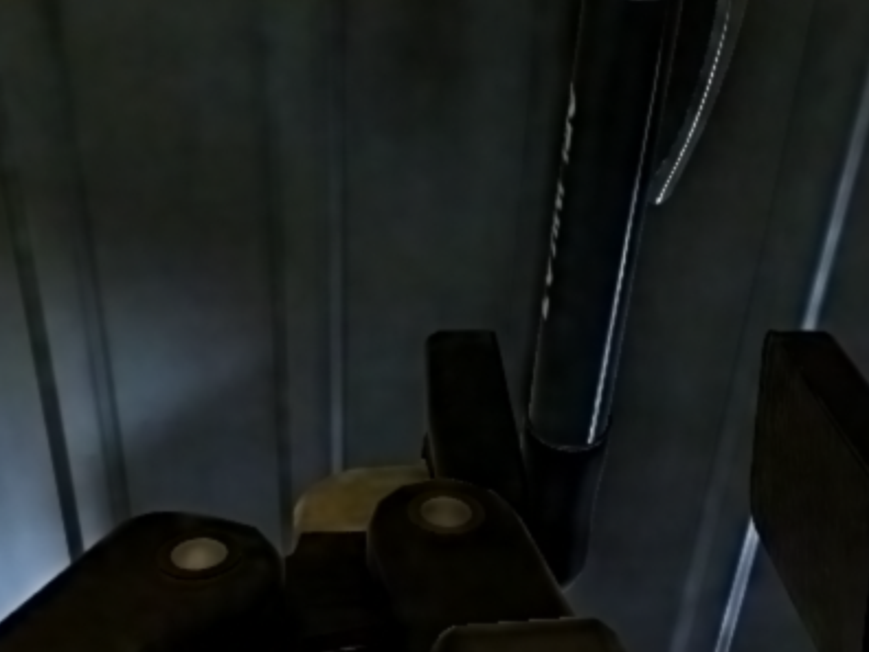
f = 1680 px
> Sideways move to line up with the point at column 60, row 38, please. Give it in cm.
5.7 to the left
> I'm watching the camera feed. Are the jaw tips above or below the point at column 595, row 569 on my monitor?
above
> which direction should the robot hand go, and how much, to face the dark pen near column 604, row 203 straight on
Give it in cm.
0.0 to the left and 2.0 up
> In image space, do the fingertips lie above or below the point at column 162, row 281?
below
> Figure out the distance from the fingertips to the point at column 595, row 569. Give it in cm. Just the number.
7.0
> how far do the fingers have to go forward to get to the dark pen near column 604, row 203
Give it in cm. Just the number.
0.9
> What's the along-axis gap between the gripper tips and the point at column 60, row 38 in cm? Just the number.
1.0
